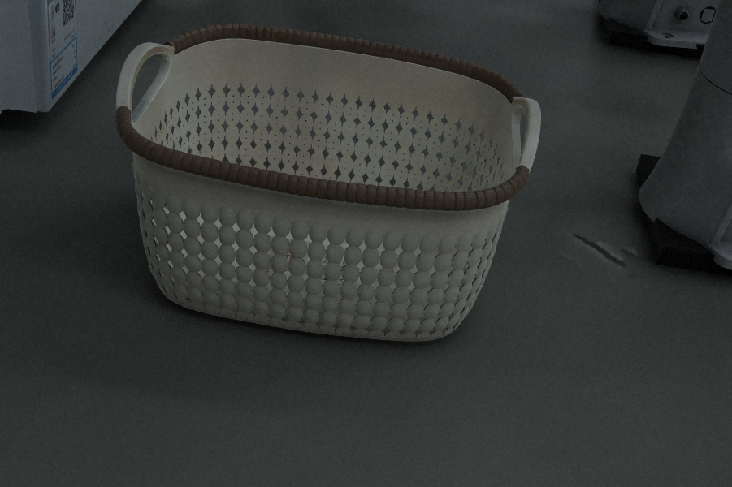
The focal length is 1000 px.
How wide is the cream basket @ (308, 230)? No need to be exact. Tell me briefly.
The width of the cream basket @ (308, 230) is 25 cm.
what depth is the cream basket @ (308, 230) at
No need to be exact. Use a full sentence.
The distance between the lens and the cream basket @ (308, 230) is 68 cm.
